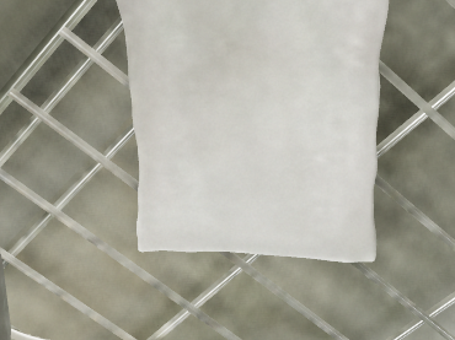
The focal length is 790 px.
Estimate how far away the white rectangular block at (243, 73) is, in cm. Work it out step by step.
Real size ≈ 6.5 cm
Edges: (129, 78), (378, 68)
Size in the image = sqrt((378 - 129)^2 + (78 - 68)^2) = 249 px
Distance = focal length * real size / size in the image = 790 * 6.5 / 249 = 20.6 cm
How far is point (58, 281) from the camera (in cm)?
30.4
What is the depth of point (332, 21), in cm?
19.5
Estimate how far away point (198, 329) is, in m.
0.311
